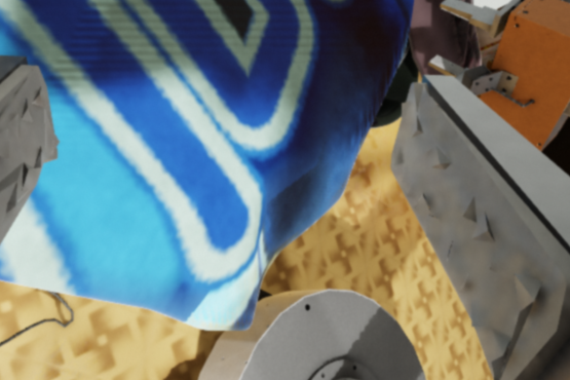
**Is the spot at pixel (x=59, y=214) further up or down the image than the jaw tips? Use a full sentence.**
The spot at pixel (x=59, y=214) is further down in the image.

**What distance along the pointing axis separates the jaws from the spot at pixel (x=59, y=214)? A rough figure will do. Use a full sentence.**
Looking down the gripper's axis, the fingertips are behind the spot at pixel (x=59, y=214) by 8 cm.

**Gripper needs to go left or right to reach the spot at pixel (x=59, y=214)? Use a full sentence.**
In this image, the spot at pixel (x=59, y=214) sits on the gripper's left.

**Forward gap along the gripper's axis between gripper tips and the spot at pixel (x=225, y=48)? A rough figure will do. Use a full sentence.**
Ignoring sideways offset, the spot at pixel (x=225, y=48) is ahead of the fingertips along the tool axis by 16 cm.

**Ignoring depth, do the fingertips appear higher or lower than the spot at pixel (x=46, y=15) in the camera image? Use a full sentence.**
In the camera image, the fingertips appear lower than the spot at pixel (x=46, y=15).

